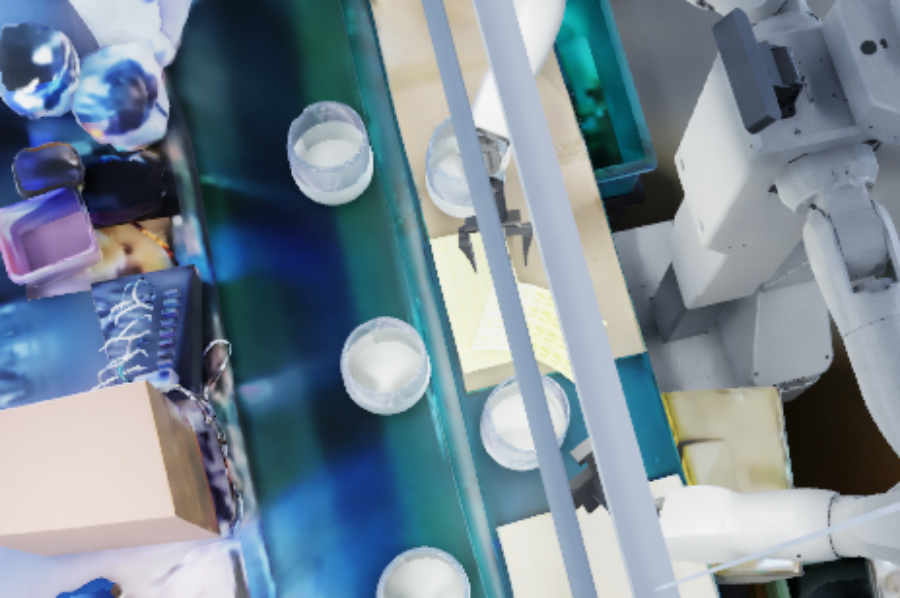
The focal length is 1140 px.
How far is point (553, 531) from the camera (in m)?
2.152
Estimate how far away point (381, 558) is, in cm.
212.8
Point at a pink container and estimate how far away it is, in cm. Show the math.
Position in the image: (34, 224)
Opposite edges: (2, 253), (91, 223)
Span in pixels = sqrt((91 - 2)^2 + (253 - 223)^2) = 94 px
Real span: about 17.0 cm
Depth = focal length * real span / span in pixels = 1140 * 17.0 / 94 = 206.2 cm
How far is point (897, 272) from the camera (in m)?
1.654
